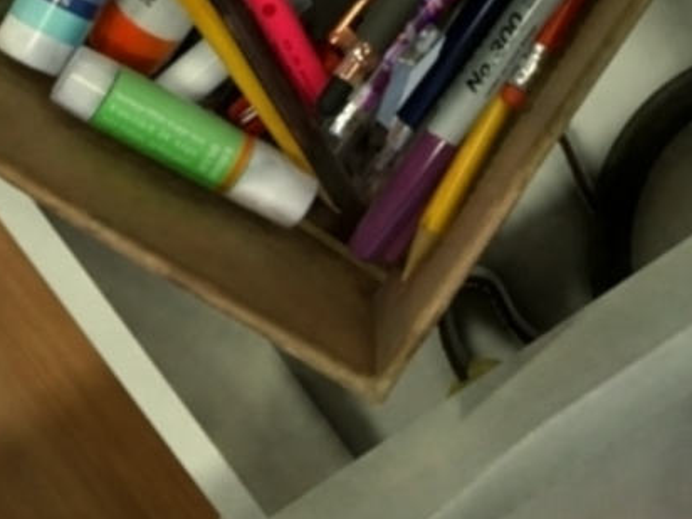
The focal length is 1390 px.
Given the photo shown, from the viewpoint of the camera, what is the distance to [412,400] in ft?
1.930

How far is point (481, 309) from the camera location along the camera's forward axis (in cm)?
57.7

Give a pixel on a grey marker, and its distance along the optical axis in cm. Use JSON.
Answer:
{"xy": [429, 153], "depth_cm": 40.8}

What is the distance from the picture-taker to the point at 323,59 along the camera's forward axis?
422 millimetres

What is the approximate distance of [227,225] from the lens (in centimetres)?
42.8

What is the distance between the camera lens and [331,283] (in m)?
0.439

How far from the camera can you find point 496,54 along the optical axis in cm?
39.5

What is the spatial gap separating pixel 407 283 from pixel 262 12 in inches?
3.57

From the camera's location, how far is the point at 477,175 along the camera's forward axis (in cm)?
41.8

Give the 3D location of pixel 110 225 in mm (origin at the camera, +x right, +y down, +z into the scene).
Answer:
(-60, -9, 369)

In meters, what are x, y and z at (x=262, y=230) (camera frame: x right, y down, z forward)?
(-0.026, -0.009, 0.445)

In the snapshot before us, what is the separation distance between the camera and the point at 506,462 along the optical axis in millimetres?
356

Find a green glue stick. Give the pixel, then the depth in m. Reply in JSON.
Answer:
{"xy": [244, 175], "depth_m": 0.419}
